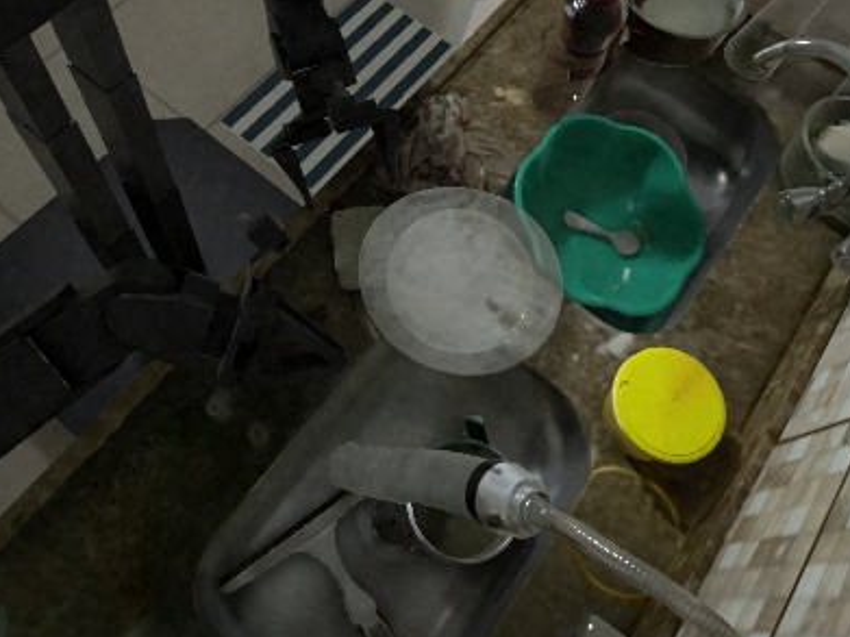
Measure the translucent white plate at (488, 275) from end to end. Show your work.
Actual size ≈ 23.0 cm
Edge pixels: (358, 281), (562, 281)
Size in pixels = 562 - 358 = 204 px
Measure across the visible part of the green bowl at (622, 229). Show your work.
Actual size ≈ 27.5 cm
Edge pixels: (562, 119), (666, 308)
Size in pixels = sqrt((666 - 562)^2 + (308 - 119)^2) = 216 px
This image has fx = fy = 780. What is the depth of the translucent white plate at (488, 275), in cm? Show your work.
Distance = focal length * actual size / size in pixels = 780 * 23.0 / 204 = 87.9 cm
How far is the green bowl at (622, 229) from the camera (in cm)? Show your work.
Distance = focal length * actual size / size in pixels = 780 * 27.5 / 216 = 99.3 cm
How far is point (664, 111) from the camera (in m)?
1.19
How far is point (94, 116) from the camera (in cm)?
106.8
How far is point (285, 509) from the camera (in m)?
0.90
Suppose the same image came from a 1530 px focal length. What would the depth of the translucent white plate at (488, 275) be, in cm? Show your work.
Distance = focal length * actual size / size in pixels = 1530 * 23.0 / 204 = 172.5 cm
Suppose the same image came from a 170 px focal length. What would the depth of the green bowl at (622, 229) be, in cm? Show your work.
Distance = focal length * actual size / size in pixels = 170 * 27.5 / 216 = 21.6 cm
